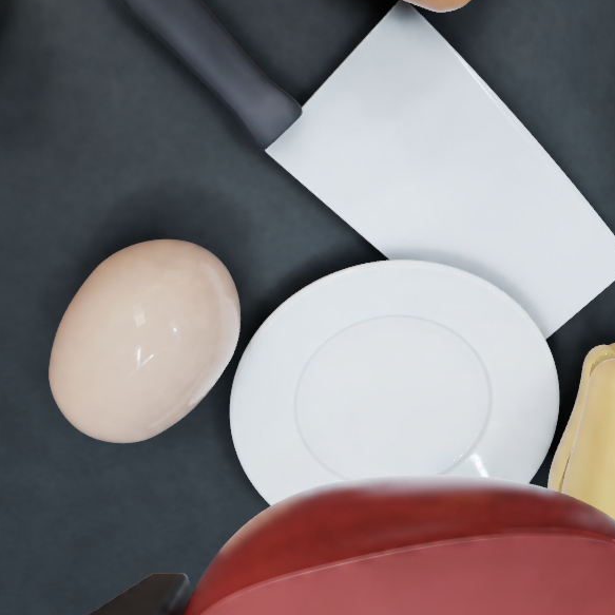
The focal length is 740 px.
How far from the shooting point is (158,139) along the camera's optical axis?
20.4 centimetres

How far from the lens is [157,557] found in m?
0.255

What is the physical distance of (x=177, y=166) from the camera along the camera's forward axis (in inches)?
8.16

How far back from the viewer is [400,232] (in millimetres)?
209

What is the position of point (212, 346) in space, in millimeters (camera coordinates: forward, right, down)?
(186, -24, 10)

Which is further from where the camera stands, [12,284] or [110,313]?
[12,284]

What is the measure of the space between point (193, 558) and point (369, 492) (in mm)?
201

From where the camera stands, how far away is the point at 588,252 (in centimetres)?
21.4

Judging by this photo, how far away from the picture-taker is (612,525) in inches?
2.49

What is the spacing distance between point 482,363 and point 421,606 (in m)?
0.163

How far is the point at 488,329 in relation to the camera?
21.7cm

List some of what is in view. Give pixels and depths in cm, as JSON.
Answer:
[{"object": "egg", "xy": [146, 377], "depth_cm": 18.1}, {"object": "white rectangular kitchen utensil", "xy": [383, 148], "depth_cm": 19.9}]

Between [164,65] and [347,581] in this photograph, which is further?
[164,65]

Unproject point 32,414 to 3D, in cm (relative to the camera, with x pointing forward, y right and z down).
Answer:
(23.4, -8.5, 3.3)

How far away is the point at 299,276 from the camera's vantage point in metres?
0.219

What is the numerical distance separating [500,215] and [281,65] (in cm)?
7.4

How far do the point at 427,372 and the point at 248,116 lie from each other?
0.306 ft
